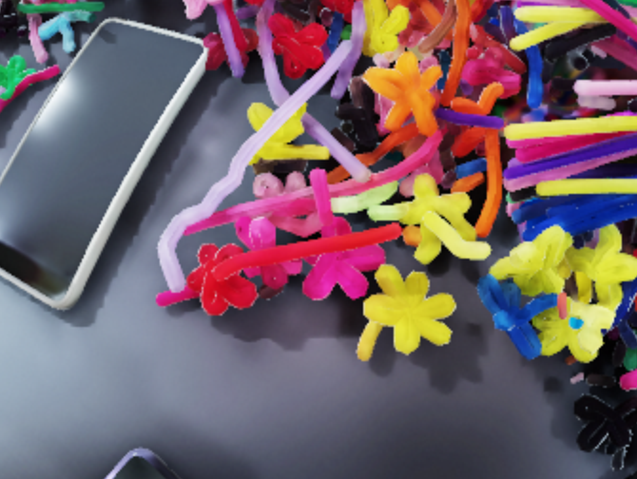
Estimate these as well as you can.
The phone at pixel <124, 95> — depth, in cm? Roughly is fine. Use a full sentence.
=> In this image, the depth of the phone at pixel <124, 95> is roughly 25 centimeters.
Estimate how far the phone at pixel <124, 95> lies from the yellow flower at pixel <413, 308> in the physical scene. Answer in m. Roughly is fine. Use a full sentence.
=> The yellow flower at pixel <413, 308> and the phone at pixel <124, 95> sit about 0.19 meters from each other.
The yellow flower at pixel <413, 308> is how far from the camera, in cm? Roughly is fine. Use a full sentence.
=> The camera is separated from the yellow flower at pixel <413, 308> by 20 centimeters.
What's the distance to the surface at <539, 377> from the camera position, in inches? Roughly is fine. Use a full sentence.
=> From the viewpoint of this photo, the surface at <539, 377> is 8 inches away.
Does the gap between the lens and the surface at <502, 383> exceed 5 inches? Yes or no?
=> yes
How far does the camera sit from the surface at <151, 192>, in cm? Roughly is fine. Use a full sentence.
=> Looking through the camera, the surface at <151, 192> is about 24 centimeters away.
